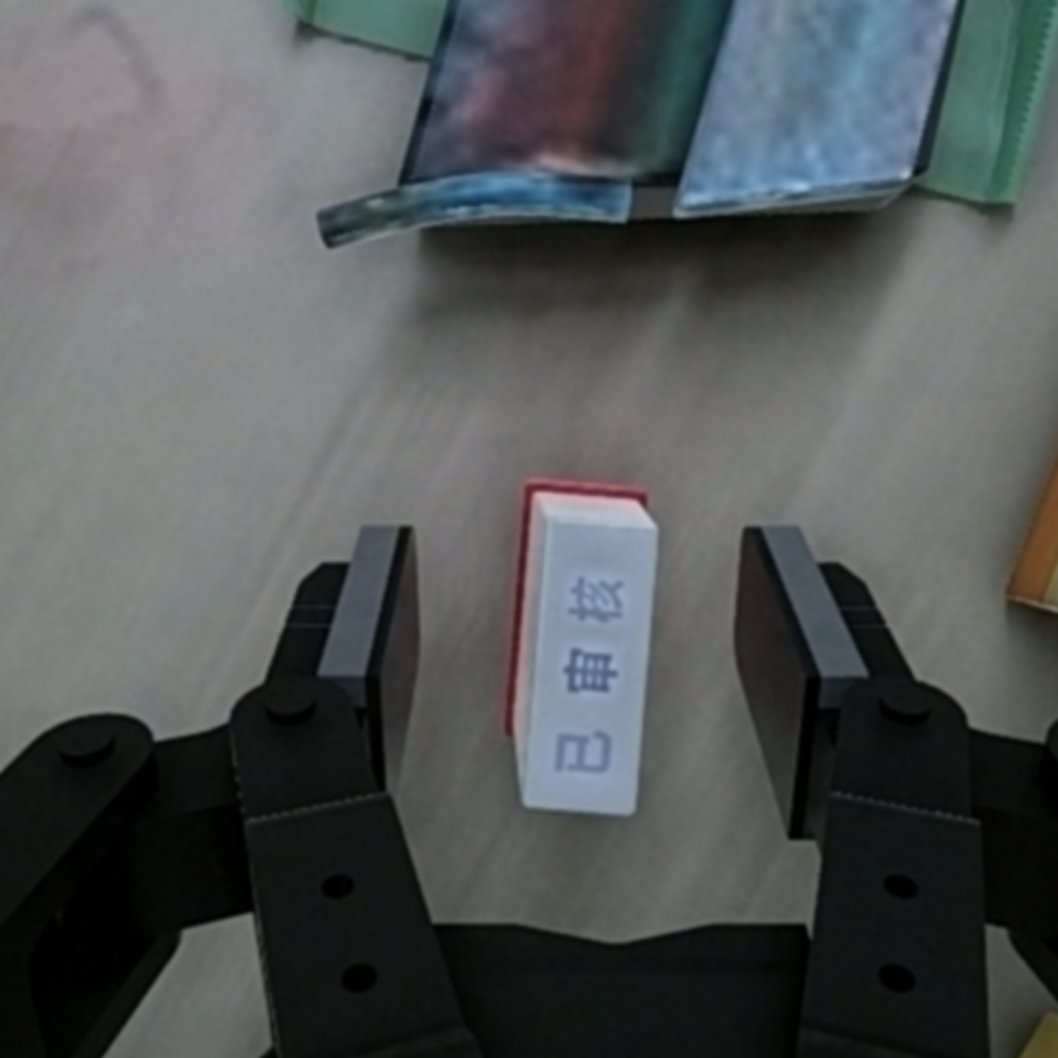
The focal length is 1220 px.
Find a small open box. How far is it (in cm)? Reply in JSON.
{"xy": [739, 33], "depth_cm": 17.0}
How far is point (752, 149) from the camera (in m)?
0.17
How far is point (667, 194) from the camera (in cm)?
18.1
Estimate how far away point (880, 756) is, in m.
0.11
